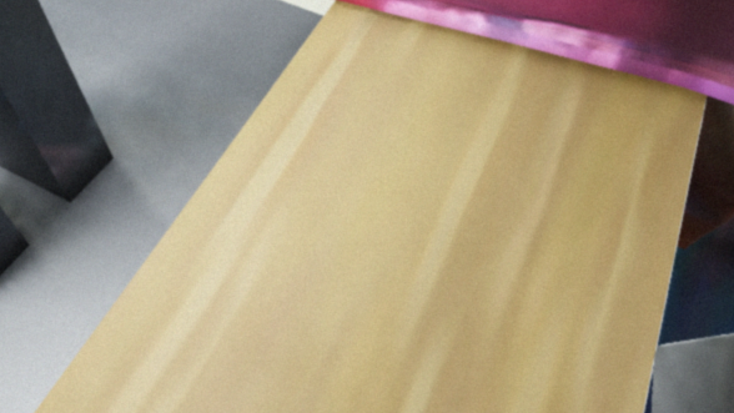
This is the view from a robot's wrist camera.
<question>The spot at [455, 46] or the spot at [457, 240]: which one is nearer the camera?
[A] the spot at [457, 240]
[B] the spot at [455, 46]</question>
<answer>[A] the spot at [457, 240]</answer>
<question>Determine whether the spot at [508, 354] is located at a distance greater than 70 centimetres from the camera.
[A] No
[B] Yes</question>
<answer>[A] No</answer>
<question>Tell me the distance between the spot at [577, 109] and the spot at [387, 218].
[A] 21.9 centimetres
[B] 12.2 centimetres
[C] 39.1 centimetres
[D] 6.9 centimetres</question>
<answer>[B] 12.2 centimetres</answer>
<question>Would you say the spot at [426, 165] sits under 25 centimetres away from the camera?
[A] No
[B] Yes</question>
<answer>[A] No</answer>
